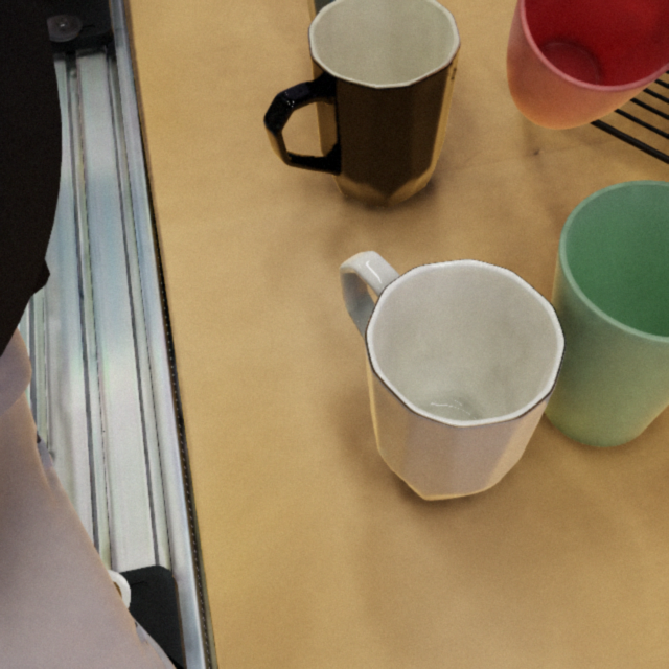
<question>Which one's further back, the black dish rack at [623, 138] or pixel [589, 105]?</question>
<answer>the black dish rack at [623, 138]</answer>
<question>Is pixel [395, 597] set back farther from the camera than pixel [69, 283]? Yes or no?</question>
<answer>no</answer>
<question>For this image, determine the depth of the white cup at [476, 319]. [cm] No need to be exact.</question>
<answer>approx. 41 cm</answer>
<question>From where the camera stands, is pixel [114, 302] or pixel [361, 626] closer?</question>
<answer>pixel [361, 626]</answer>
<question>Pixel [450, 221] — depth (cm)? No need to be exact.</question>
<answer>approx. 54 cm</answer>
